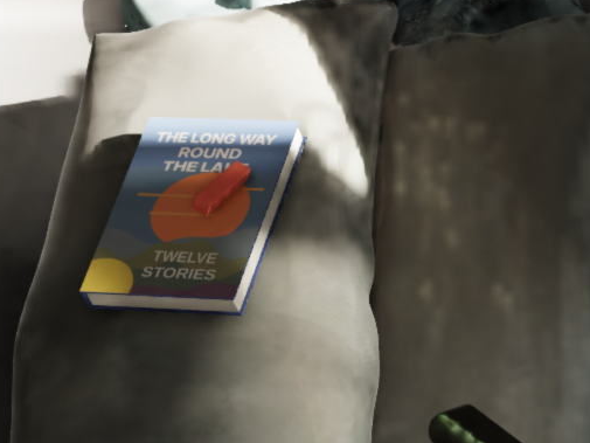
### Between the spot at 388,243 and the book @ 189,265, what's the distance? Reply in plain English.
I'd say 0.24 meters.

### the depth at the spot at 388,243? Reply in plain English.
I'd say 3.61 meters.

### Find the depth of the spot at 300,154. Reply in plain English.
Looks like 3.59 meters.

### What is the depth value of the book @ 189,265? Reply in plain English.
I'd estimate 3.49 meters.

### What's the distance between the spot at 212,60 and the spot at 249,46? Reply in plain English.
That's roughly 0.04 meters.

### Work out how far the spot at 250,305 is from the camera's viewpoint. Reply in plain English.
It's about 3.47 meters away.

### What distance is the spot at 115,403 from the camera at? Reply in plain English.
Around 3.44 meters.

